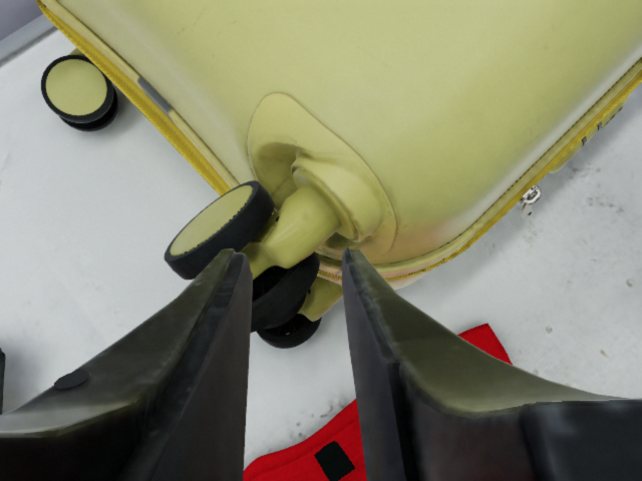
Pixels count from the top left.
Q: Work out how far pixel column 563, row 71 is from the camera's viewpoint. (in centimetres) No need to be exact.
A: Roughly 23 centimeters
Q: Work out how far pixel column 348, row 136 is from the camera's viewpoint. (in centimetres) No need to be exact.
A: Roughly 20 centimeters
Q: Work out how far pixel column 275, row 324 is from the camera's viewpoint. (in centimetres) No need to be exact.
A: Roughly 35 centimeters
Q: Work out how far pixel column 65, row 209 is from the camera's viewpoint. (in centimetres) No need to be exact.
A: Roughly 45 centimeters
